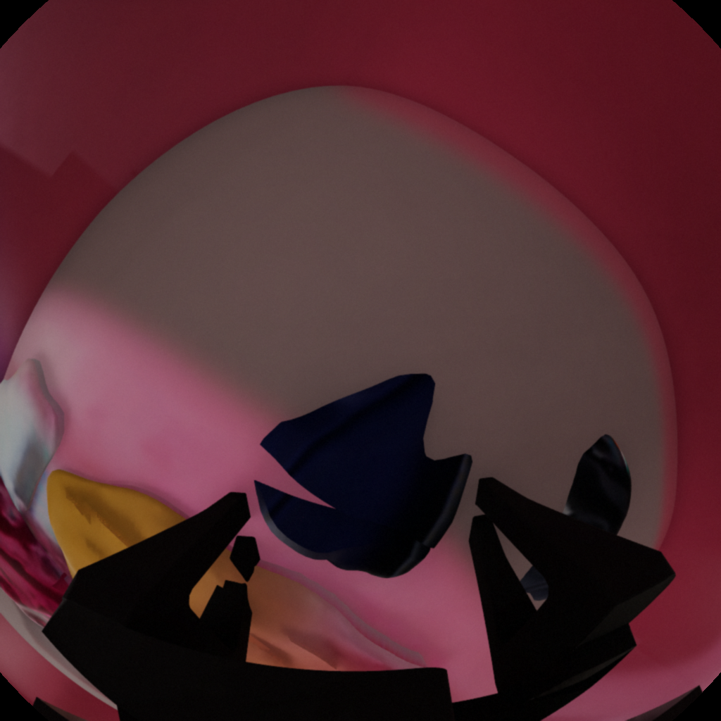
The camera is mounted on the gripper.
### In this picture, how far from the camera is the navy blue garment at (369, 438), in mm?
It's 77 mm away.

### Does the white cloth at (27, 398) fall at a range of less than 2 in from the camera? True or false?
false

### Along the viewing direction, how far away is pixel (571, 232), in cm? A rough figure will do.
Around 8 cm.

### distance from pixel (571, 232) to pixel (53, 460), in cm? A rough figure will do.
It's about 21 cm.

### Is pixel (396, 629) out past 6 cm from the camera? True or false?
true

